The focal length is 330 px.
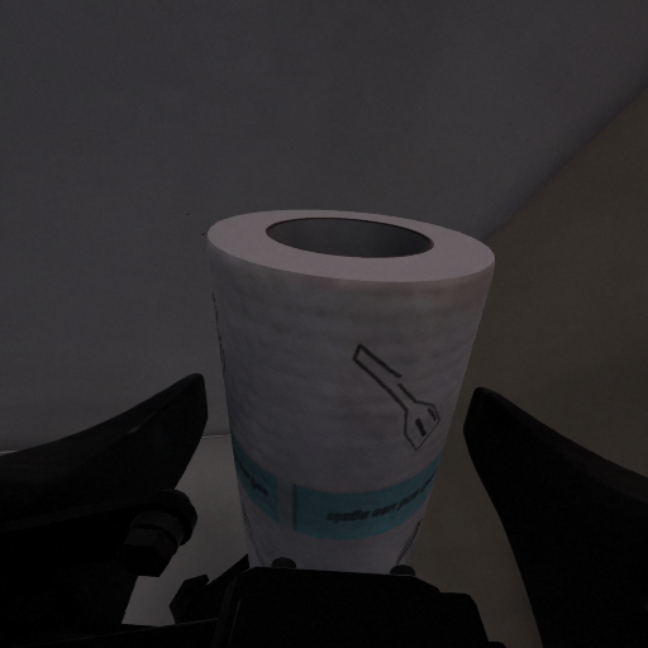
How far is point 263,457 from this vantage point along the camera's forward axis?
0.093 meters

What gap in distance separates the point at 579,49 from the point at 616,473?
41.2cm

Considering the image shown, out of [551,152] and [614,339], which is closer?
[614,339]

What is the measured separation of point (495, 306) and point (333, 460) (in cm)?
47.1

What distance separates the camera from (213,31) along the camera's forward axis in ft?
0.776

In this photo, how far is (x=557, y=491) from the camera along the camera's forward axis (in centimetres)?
7.7

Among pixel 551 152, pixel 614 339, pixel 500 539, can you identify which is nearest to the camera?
pixel 614 339

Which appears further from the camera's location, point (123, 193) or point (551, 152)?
point (551, 152)

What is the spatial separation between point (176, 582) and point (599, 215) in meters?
0.971

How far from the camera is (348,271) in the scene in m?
0.066

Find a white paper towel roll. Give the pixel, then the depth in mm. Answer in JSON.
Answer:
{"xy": [327, 444], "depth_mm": 81}

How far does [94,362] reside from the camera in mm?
515

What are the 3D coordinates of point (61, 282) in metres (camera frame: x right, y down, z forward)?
(-0.304, -0.048, 0.380)

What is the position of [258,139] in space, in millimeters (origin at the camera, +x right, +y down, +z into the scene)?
(-60, -170, 304)

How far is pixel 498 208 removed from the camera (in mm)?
451

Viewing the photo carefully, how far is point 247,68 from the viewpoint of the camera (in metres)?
0.259

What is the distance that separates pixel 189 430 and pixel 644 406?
17.18 inches

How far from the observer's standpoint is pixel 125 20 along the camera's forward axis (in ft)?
0.728
